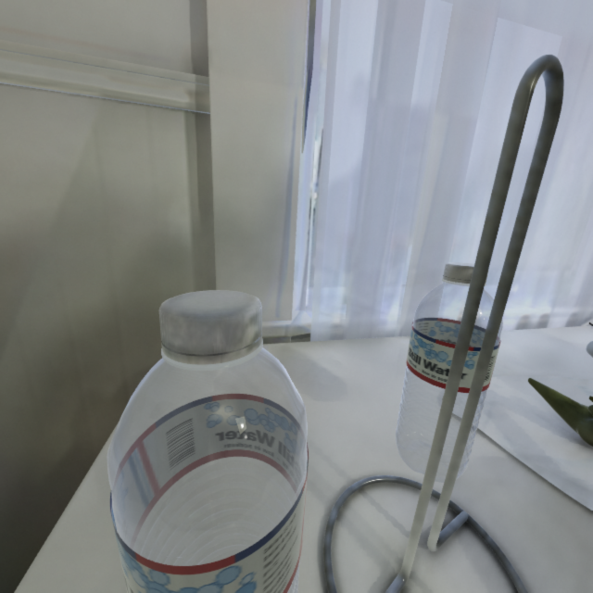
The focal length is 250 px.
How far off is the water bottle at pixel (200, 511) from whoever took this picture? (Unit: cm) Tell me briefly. About 5.8 centimeters from the camera.
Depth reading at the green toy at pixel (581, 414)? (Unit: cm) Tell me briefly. The green toy at pixel (581, 414) sits about 27.3 centimeters away.
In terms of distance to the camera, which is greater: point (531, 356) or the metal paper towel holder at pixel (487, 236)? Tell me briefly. Point (531, 356), it's more distant.
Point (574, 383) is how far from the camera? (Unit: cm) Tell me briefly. Approximately 38.7 centimeters.
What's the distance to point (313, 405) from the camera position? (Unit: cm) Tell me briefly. Maybe 31.8 centimeters.
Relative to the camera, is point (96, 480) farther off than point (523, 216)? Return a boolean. True
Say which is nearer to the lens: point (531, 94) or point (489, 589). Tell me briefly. point (531, 94)
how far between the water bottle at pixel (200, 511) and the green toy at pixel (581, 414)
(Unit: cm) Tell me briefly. approx 40.3 centimeters
